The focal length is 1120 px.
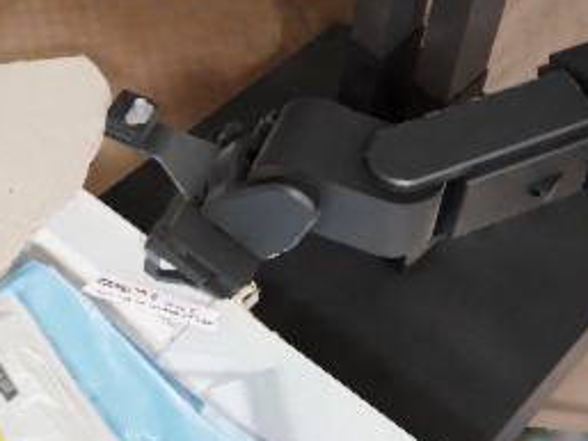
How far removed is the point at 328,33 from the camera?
1742 millimetres

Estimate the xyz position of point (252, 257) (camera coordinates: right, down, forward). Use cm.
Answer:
(-2.6, 2.4, 74.7)

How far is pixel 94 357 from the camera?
30.76 inches

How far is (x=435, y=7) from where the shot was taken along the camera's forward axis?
112.7cm

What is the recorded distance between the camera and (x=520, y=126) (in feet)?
2.176

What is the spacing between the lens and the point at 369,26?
122.4 cm

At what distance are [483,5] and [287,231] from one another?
1.700 ft

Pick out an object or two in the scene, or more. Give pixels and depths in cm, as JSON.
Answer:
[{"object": "blue pack", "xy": [152, 426], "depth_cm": 75.6}, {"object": "handwritten price sign", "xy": [211, 318], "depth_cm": 87.7}]

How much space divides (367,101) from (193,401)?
1.862 feet

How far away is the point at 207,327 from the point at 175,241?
0.156 metres

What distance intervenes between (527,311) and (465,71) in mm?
419

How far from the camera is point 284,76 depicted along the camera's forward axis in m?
1.685

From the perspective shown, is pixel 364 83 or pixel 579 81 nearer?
pixel 579 81

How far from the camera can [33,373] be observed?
76.1 cm

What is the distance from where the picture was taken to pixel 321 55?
5.622 ft

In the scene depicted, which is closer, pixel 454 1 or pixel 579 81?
pixel 579 81

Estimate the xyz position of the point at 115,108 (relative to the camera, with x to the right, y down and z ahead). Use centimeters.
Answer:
(-11.1, -7.1, 71.4)
